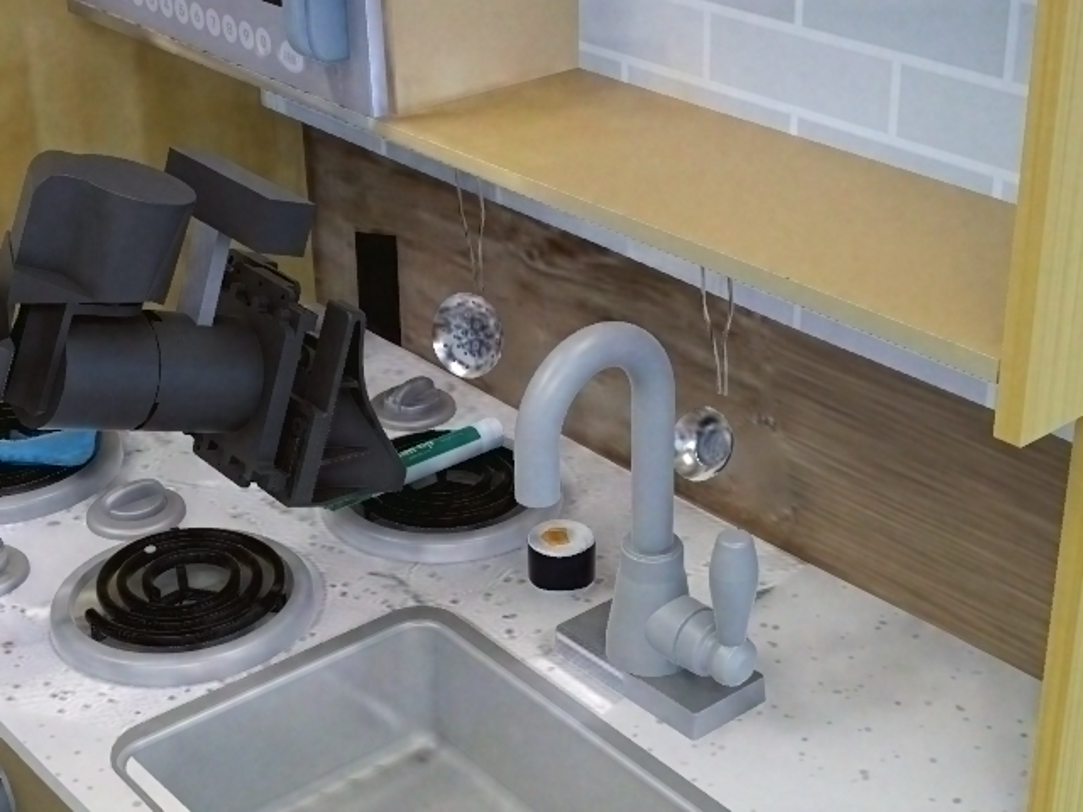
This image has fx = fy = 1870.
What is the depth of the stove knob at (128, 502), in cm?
102.0
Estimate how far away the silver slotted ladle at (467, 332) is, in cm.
109.1
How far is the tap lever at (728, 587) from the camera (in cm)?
81.8
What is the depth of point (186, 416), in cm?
86.4
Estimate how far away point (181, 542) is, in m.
0.972
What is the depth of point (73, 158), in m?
0.815
